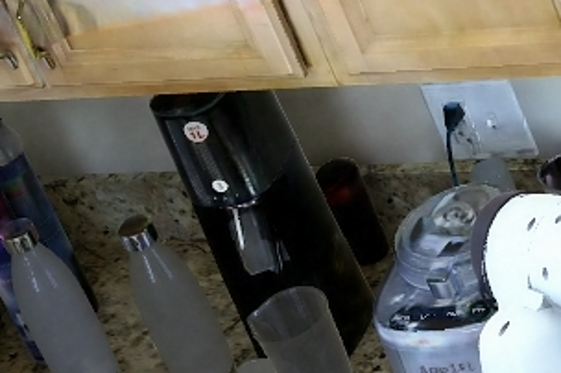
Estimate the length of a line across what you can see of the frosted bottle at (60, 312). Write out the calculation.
True span ≈ 8.3 cm
Edge pixels: (29, 328), (88, 299)
Apparent span = √((88 - 29)² + (328 - 299)²) = 66 px
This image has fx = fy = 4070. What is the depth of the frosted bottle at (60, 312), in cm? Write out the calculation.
Depth = focal length × true span / apparent span = 4070 × 8.3 / 66 = 511.8 cm
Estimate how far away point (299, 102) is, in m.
5.207
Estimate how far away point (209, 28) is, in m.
4.695
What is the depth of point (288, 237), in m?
4.998
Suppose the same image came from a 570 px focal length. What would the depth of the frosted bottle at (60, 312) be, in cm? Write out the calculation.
Depth = focal length × true span / apparent span = 570 × 8.3 / 66 = 71.7 cm
